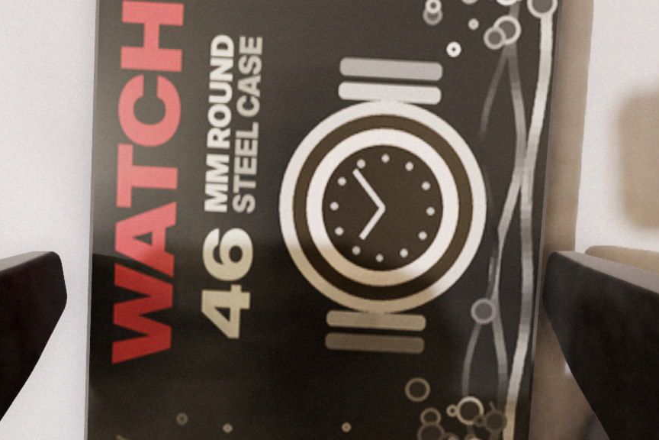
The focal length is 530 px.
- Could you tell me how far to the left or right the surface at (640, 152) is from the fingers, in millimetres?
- right: 71 millimetres
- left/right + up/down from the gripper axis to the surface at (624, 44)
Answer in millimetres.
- right: 66 millimetres, up: 40 millimetres
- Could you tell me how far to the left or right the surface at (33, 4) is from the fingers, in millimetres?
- left: 58 millimetres
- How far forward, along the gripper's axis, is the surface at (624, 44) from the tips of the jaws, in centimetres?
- 3.0 centimetres
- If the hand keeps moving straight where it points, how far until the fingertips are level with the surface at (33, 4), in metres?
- 0.034 metres
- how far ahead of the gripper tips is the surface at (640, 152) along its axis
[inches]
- 0.9 inches
